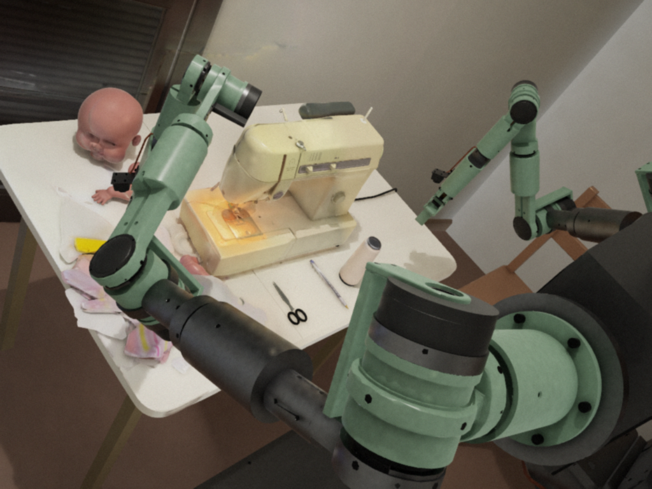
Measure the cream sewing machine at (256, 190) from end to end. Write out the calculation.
Real span ~ 43.6 cm
Opposite edges: (180, 210), (380, 158)
Span in the image = sqrt((380 - 180)**2 + (210 - 158)**2) = 207 px
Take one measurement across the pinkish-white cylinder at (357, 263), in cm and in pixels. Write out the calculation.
Real span ~ 13.3 cm
Opposite edges: (344, 283), (376, 237)
Span in the image = sqrt((376 - 344)**2 + (283 - 237)**2) = 56 px
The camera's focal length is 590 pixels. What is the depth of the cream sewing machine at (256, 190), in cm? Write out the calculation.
Distance = focal length * real span / span in the image = 590 * 43.6 / 207 = 124.3 cm
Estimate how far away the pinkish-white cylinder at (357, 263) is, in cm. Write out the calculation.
Distance = focal length * real span / span in the image = 590 * 13.3 / 56 = 140.1 cm
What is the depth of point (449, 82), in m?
2.231
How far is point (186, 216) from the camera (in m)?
1.209
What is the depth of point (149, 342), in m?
1.012
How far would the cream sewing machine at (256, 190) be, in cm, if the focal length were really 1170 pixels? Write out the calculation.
Distance = focal length * real span / span in the image = 1170 * 43.6 / 207 = 246.4 cm
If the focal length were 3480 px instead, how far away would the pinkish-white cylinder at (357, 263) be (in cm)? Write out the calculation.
Distance = focal length * real span / span in the image = 3480 * 13.3 / 56 = 826.5 cm
